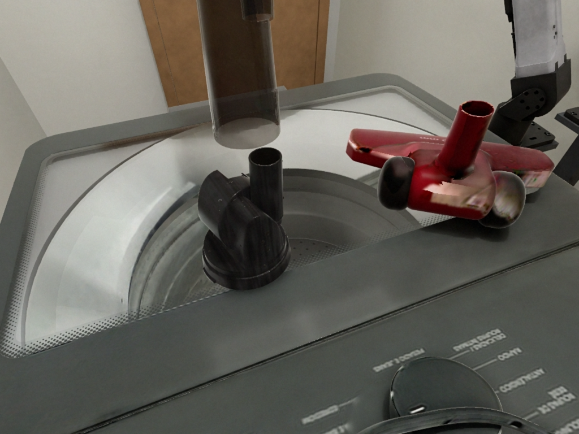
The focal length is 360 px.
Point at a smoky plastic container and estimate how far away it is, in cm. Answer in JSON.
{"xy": [242, 117], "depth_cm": 47.5}
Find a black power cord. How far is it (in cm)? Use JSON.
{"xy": [521, 426], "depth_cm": 20.0}
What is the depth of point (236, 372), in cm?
28.2
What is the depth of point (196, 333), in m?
0.304
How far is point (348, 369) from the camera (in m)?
0.271
